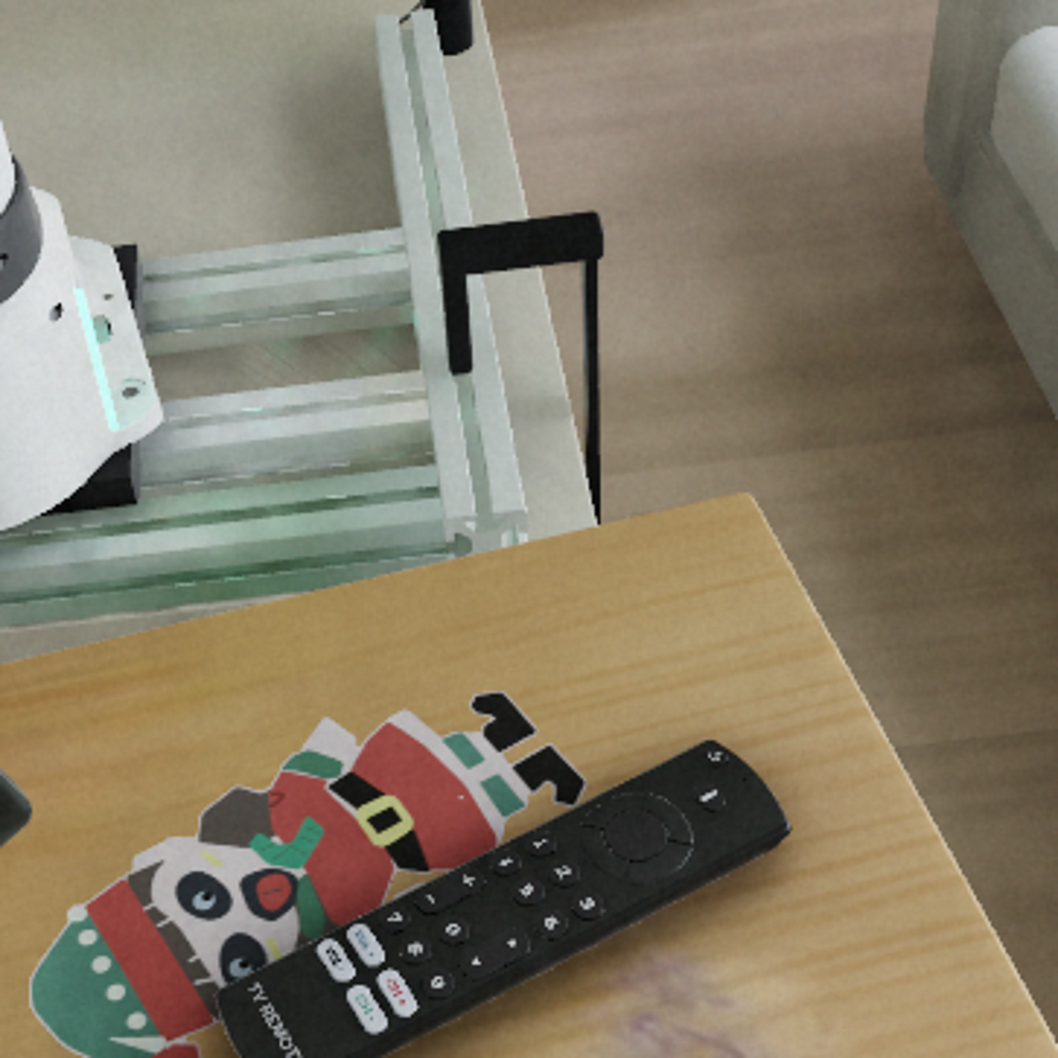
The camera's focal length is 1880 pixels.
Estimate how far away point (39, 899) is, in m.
0.527
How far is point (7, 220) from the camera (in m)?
0.797
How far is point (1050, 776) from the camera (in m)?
1.667
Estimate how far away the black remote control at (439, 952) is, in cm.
50.2
